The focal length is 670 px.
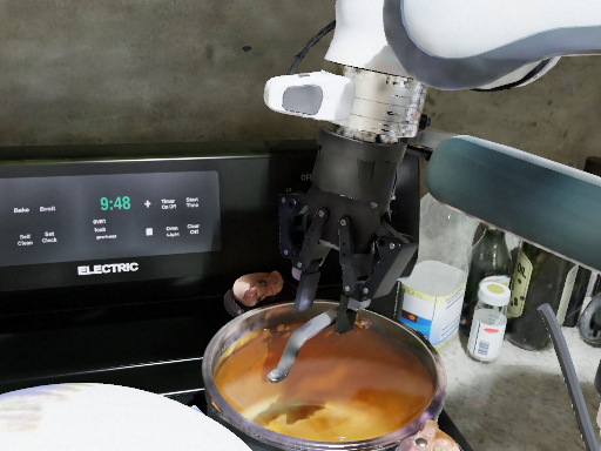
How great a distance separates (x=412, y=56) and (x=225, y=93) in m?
0.444

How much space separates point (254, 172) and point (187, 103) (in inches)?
5.44

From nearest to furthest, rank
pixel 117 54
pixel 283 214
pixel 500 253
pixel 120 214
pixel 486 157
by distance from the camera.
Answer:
pixel 486 157
pixel 283 214
pixel 120 214
pixel 117 54
pixel 500 253

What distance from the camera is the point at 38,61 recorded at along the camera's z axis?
0.747 meters

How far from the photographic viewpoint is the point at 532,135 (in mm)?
985

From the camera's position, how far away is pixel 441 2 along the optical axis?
15.29 inches

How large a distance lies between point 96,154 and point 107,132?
101 millimetres

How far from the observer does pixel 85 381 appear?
79.6 cm

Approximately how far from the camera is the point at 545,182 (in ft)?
0.757

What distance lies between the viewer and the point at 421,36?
0.401 meters

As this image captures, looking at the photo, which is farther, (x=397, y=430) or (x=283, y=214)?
(x=283, y=214)

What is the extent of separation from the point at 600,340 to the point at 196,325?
602 mm

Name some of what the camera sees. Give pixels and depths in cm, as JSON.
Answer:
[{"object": "small jar", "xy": [484, 323], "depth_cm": 93.4}]

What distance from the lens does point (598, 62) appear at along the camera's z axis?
0.965m

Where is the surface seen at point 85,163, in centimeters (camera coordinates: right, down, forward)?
(-22.5, -6.4, 70.0)

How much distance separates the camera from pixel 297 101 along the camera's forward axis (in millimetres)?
523

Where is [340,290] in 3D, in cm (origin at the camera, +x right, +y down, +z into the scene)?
(5.3, 8.5, 87.3)

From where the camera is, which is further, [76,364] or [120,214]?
[76,364]
